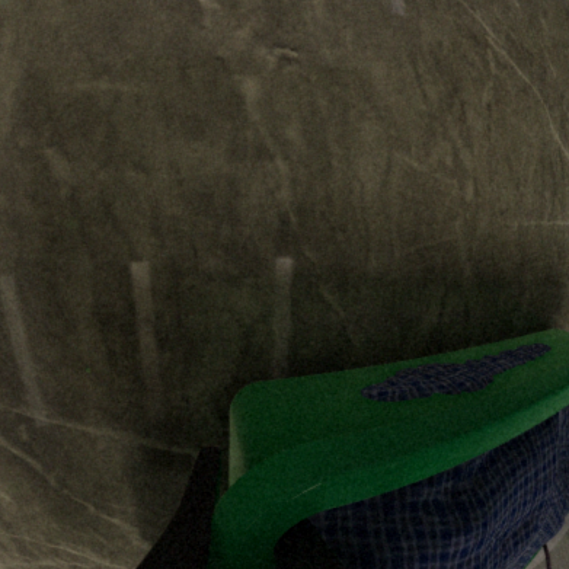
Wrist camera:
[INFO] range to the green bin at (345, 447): 2.5 inches.
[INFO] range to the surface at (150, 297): 4.4 inches.
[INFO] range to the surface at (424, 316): 5.9 inches.
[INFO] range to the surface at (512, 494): 3.9 inches.
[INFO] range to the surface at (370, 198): 5.0 inches.
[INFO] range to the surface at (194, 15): 3.6 inches.
